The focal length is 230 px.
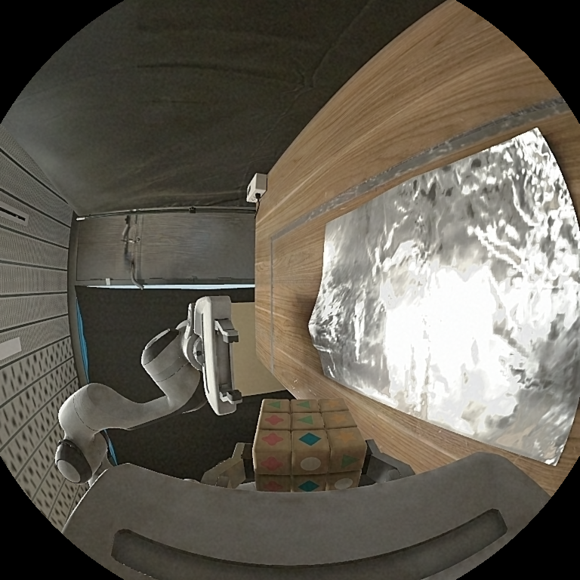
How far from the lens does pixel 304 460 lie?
89mm

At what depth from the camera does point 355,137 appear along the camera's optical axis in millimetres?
336

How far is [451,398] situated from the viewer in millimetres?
193

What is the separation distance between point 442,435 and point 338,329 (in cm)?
25.2

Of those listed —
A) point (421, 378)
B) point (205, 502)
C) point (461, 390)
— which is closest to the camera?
point (205, 502)

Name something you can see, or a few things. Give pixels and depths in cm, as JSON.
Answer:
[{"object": "white power strip box", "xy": [260, 182], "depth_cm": 78.4}, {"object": "shiny silver sheet", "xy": [470, 352], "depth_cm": 18.1}]

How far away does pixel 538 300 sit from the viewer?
0.373 feet

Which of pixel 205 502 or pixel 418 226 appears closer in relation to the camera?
pixel 205 502

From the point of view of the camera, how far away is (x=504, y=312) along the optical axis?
14.7 centimetres

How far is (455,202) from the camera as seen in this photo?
0.191 meters

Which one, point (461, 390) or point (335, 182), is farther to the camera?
point (335, 182)

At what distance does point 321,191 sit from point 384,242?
21.8 centimetres

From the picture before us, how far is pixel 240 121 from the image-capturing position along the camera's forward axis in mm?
467

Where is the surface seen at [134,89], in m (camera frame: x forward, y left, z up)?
(0.266, 0.322, 0.416)

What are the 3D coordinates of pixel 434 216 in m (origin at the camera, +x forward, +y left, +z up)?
(0.220, -0.167, 0.085)

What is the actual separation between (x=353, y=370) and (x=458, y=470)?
30.7cm

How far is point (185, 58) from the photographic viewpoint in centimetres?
22.9

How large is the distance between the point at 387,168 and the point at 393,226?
0.092m
